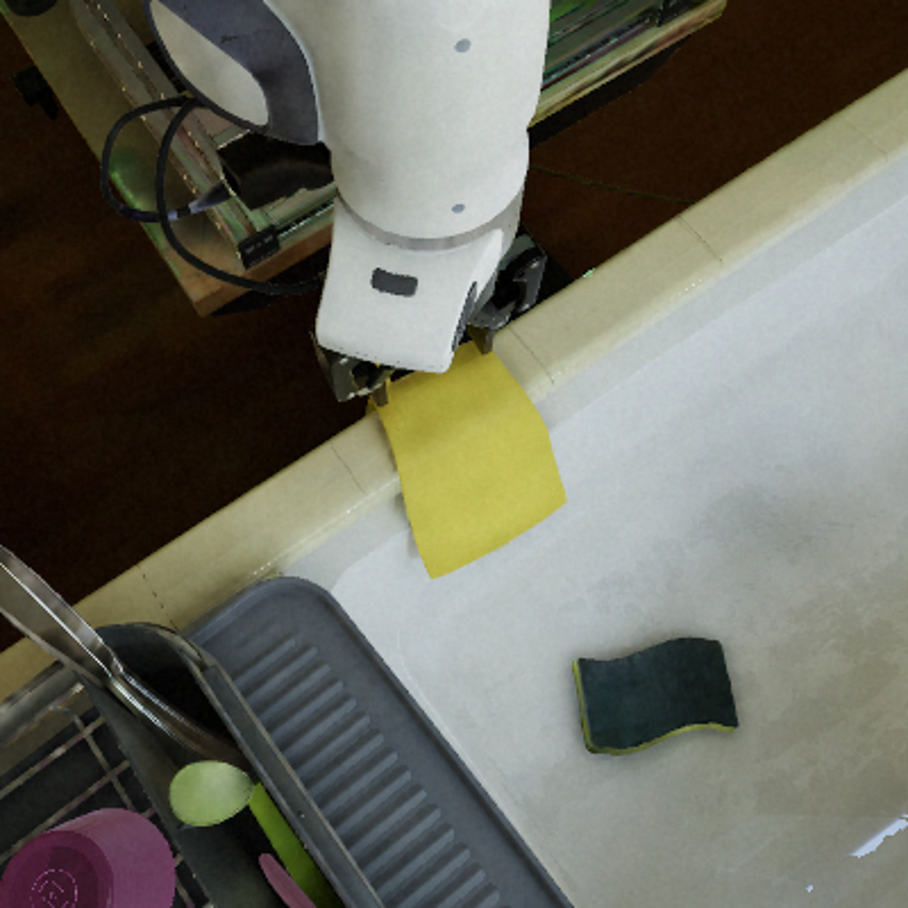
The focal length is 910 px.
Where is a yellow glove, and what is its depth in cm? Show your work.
Position in the image: (495, 486)
Edge pixels: (401, 484), (542, 418)
Apparent size = sqrt((542 - 401)^2 + (484 - 418)^2) = 156 px
Physical size ≈ 11.2 cm
Distance from the camera = focal length * physical size / apparent size = 910 * 11.2 / 156 = 65.3 cm
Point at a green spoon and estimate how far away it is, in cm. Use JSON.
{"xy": [212, 793], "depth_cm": 42.6}
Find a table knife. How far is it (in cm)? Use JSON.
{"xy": [17, 611], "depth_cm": 42.9}
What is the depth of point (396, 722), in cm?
53.7
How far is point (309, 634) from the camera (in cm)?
56.1
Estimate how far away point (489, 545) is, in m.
0.659
